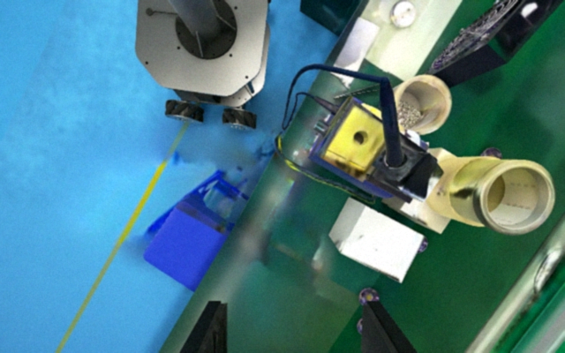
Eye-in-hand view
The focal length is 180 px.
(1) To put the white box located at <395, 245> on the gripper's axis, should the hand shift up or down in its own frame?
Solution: For pointing at the white box located at <395, 245>, the required vertical shift in the gripper's frame is down.
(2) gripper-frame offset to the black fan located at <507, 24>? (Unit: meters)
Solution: Move 0.286 meters right, 0.267 meters up and 0.158 meters forward.
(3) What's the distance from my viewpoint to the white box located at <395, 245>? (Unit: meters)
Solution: That's 0.308 meters.
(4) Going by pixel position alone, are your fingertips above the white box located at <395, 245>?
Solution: No.
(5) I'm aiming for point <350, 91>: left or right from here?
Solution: That's right.
